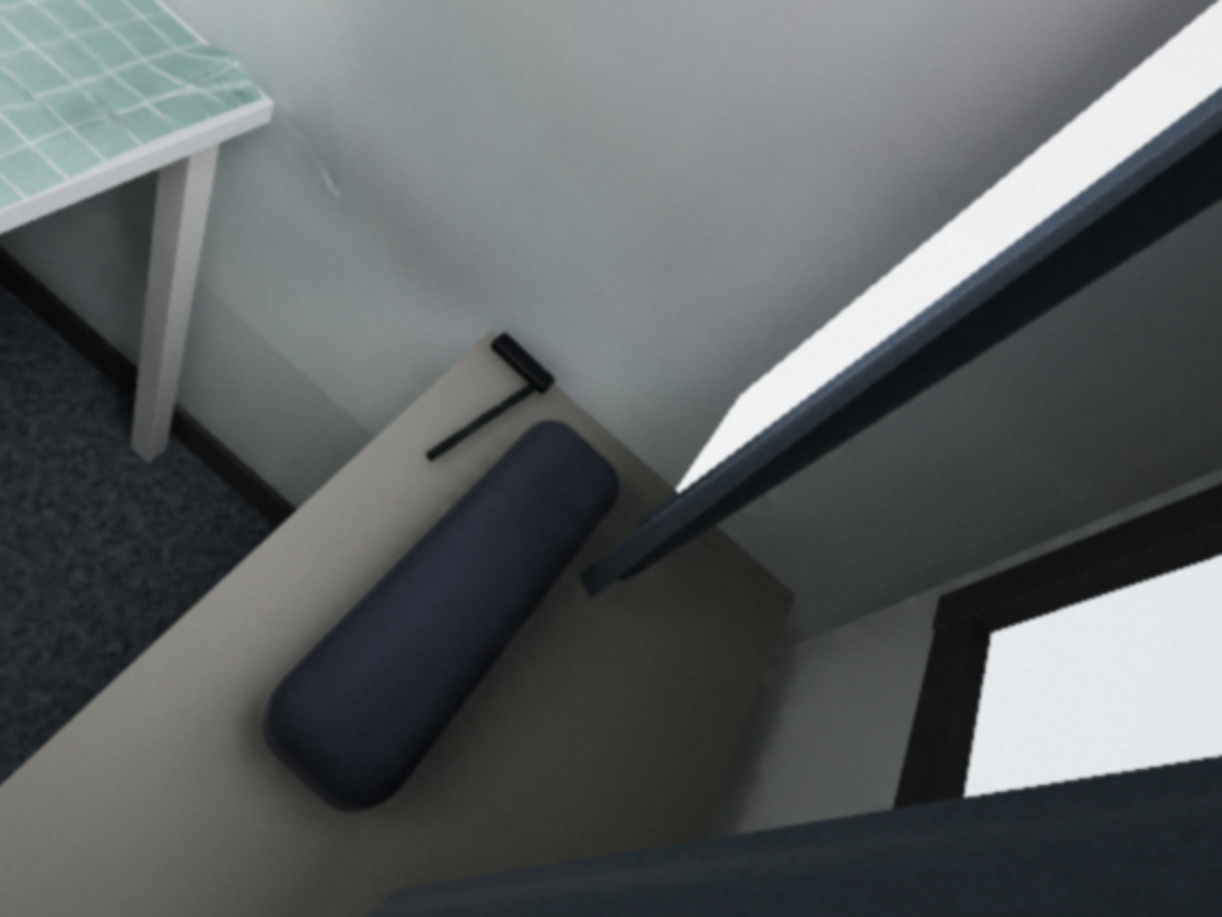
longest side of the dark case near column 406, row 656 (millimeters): 344
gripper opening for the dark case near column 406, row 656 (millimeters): 103
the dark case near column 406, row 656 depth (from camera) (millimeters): 523
